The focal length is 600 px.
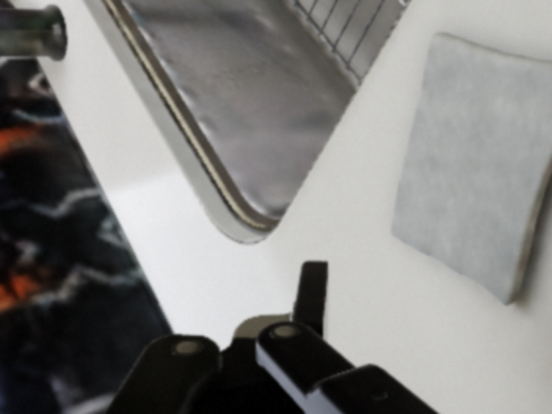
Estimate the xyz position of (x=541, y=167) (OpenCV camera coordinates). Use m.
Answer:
(0.103, -0.016, 0.226)

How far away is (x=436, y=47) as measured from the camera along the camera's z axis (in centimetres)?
26.4

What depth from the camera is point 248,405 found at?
11.2 cm

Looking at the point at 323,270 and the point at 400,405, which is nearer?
the point at 400,405

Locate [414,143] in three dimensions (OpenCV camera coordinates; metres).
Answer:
(0.066, -0.030, 0.283)

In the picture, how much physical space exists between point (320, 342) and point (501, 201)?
164mm

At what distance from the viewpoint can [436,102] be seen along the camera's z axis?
26.9 cm

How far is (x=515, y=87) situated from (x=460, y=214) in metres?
0.06

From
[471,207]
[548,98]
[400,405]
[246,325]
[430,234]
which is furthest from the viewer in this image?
[430,234]

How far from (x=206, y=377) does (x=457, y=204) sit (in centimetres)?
19.0

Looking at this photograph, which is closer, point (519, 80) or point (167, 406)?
point (167, 406)

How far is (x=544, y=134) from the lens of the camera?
0.739ft

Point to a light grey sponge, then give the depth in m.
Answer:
[504,137], 0.243 m

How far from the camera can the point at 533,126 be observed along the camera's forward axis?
0.23 m

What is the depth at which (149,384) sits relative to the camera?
0.330 ft

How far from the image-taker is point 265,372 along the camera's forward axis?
0.11 meters

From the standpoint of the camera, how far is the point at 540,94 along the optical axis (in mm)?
228

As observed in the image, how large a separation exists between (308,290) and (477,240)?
0.488 feet
